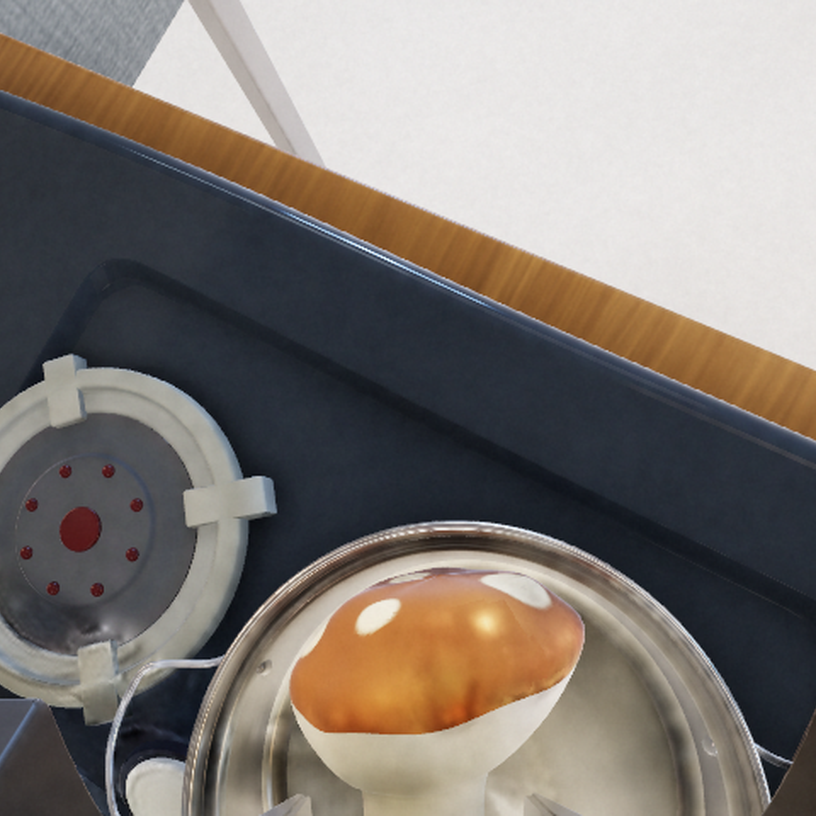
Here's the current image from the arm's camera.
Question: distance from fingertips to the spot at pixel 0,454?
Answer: 13.4 centimetres

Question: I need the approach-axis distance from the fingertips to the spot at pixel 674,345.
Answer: 10.6 centimetres

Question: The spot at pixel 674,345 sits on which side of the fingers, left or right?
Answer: right

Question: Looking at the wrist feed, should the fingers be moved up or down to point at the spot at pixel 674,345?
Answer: up

